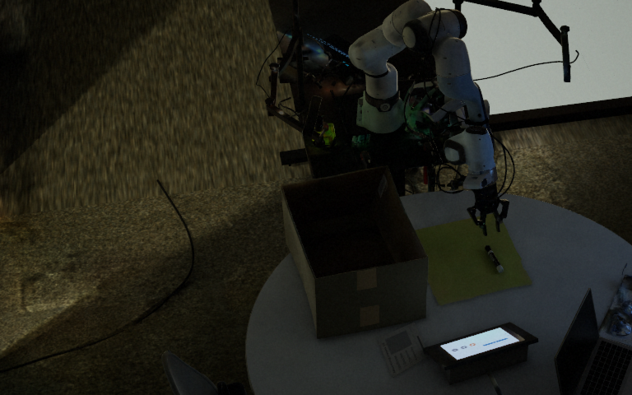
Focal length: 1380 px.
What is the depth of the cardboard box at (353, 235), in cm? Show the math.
Actual span ≈ 53.5 cm
Edge pixels: (341, 173), (373, 329)
Apparent span = √((373 − 341)² + (329 − 173)²) = 159 px
Distance from the camera = focal length × actual span / apparent span = 1380 × 53.5 / 159 = 464.3 cm
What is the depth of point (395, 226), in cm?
437.8
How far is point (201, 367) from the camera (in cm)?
518.7
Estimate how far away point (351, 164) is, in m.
4.784
